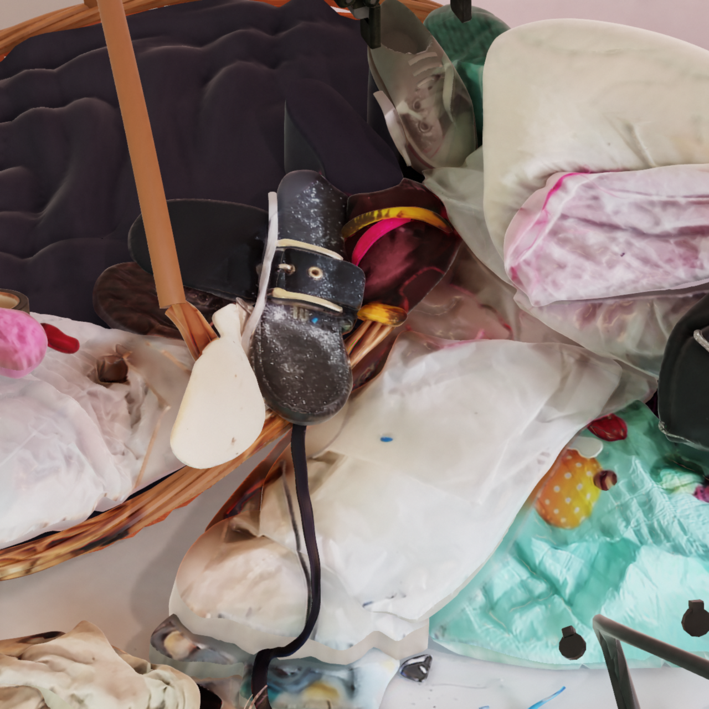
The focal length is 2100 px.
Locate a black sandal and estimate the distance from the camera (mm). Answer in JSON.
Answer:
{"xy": [300, 319], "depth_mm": 1386}

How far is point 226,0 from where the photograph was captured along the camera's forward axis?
5.657 feet

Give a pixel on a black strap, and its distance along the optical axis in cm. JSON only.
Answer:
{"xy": [305, 514], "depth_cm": 136.4}

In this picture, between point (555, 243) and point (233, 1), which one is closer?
point (555, 243)

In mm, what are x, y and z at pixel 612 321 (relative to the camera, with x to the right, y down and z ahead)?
(172, -22, 1399)

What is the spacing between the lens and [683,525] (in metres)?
1.377

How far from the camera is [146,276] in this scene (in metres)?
1.406

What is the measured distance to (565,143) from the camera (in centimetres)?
137.4

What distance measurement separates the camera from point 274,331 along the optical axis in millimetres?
1375

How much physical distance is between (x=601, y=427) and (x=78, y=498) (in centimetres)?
37.9

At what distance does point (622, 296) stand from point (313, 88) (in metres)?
0.292

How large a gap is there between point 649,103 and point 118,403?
0.401 metres

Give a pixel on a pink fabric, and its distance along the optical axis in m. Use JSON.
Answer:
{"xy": [570, 250], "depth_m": 1.380}

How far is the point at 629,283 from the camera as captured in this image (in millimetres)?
1377

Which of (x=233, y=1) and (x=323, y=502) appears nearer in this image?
(x=323, y=502)

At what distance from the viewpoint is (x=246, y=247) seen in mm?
1417

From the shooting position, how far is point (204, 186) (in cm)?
156.0

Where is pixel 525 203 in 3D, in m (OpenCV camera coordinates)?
(0.111, -0.098, 1.372)

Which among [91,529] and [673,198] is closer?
[91,529]

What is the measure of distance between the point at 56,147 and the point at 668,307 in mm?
487
